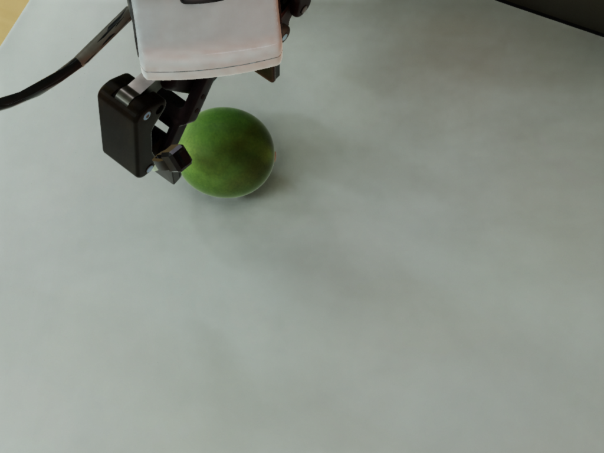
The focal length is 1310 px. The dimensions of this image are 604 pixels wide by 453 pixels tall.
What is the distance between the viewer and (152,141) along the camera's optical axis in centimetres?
71.1

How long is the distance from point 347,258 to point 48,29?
266 millimetres

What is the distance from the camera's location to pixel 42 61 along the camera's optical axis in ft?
2.889

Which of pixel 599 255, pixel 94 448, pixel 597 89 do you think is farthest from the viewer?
pixel 597 89

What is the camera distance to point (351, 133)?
854mm

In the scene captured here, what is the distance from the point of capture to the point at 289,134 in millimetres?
854

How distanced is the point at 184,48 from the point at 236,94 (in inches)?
11.71

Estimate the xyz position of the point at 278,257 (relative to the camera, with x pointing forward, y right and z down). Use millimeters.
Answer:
(815, -15, 19)

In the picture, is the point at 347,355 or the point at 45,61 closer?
the point at 347,355

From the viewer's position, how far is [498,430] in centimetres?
76.5

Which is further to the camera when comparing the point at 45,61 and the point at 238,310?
the point at 45,61

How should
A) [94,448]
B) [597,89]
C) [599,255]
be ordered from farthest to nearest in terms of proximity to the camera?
1. [597,89]
2. [599,255]
3. [94,448]

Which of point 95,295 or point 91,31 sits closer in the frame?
point 95,295

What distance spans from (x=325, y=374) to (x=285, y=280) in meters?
0.066

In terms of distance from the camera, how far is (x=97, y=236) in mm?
822

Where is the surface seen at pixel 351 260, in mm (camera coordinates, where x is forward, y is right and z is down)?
(814, 31, 21)

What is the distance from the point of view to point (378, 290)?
0.805 m

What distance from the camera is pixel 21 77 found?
87.5cm

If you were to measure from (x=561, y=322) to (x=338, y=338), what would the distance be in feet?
0.446

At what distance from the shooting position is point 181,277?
2.655 feet

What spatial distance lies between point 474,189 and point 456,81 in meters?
0.082

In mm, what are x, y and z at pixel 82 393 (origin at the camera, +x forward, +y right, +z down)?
(776, -130, 99)
